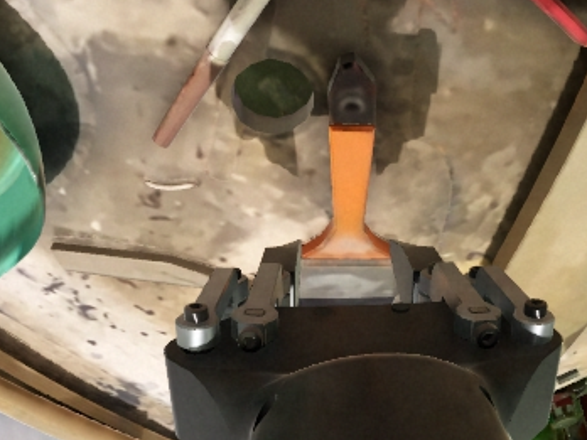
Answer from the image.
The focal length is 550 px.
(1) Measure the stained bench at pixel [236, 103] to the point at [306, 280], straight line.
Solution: Close to 110 mm.
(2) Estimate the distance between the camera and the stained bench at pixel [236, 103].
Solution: Maybe 253 mm.
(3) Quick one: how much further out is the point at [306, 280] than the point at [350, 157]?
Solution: Something like 58 mm.
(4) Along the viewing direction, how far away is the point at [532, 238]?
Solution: About 262 mm.
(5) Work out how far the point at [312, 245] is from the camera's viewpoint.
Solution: The depth is 298 mm.
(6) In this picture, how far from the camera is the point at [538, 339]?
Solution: Roughly 113 mm.
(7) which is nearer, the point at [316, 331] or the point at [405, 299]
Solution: The point at [316, 331], by the look of it.
